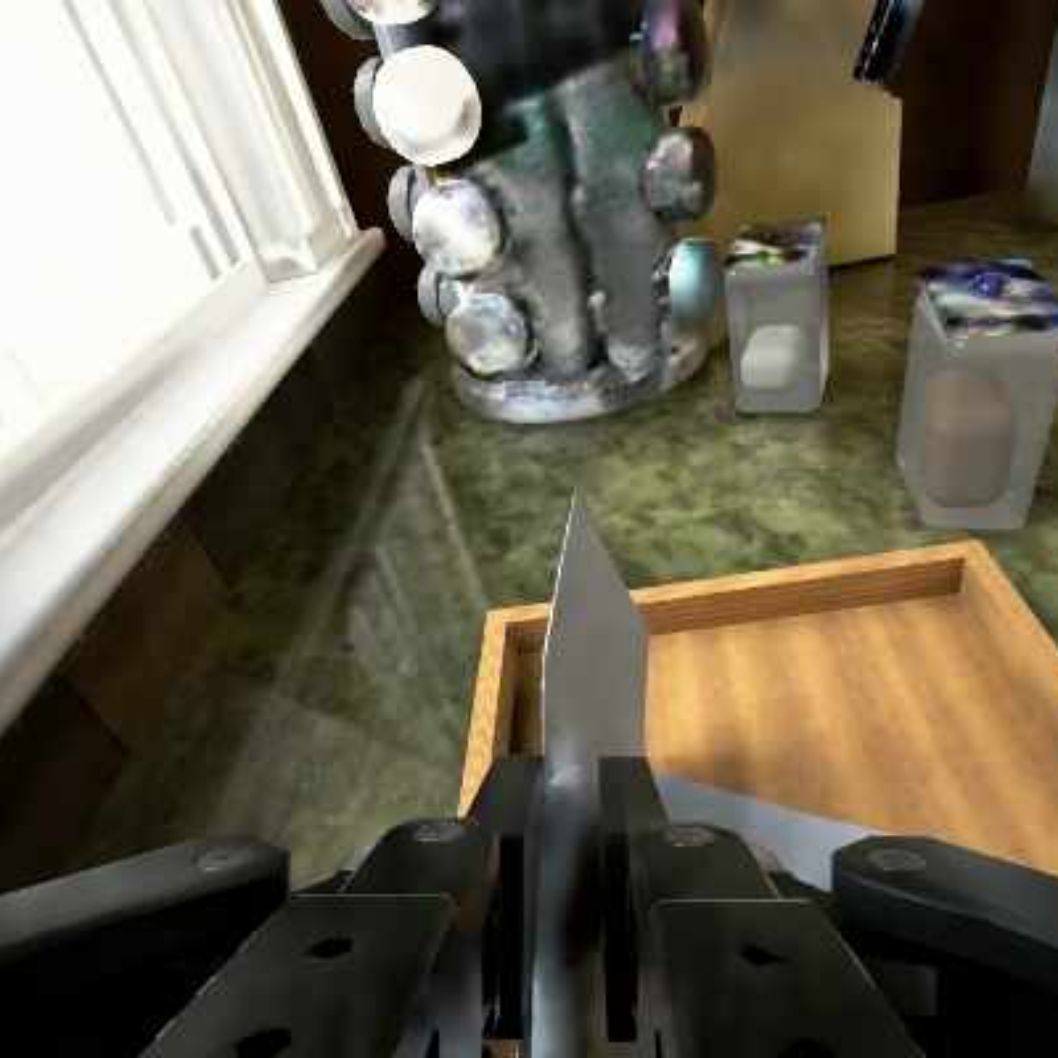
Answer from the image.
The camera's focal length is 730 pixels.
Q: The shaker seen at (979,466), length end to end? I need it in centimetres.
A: Roughly 10.3 cm
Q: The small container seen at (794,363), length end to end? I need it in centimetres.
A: Roughly 7.9 cm
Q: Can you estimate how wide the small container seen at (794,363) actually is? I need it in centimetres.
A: Roughly 5.2 cm
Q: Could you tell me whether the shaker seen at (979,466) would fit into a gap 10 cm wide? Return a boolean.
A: True
